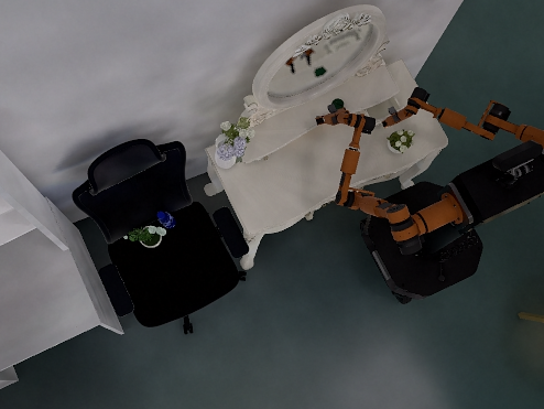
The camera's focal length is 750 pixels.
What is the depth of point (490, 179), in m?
2.56
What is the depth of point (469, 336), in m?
3.88
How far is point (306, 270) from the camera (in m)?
4.00
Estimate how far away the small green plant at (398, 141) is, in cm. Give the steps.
Real span ~ 12.1 cm
Endpoints: (390, 149), (411, 131)
Span in pixels = sqrt((411 - 390)**2 + (149 - 131)**2) = 28 px
Depth = focal length * real span / span in pixels = 750 * 12.1 / 28 = 324.1 cm
